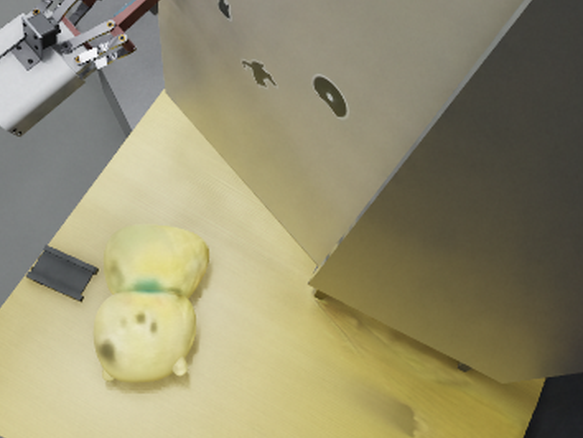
Operator: Range to the point at 519,346, in inches? Number only.
Robot: 32.2
Operator: Give me the depth of the yellow plush toy at 140,288. (Unit: inches) Number only.
Robot: 40.5
Operator: depth from camera for the point at 374,292
(Unit: inches) Number only.
Robot: 35.2
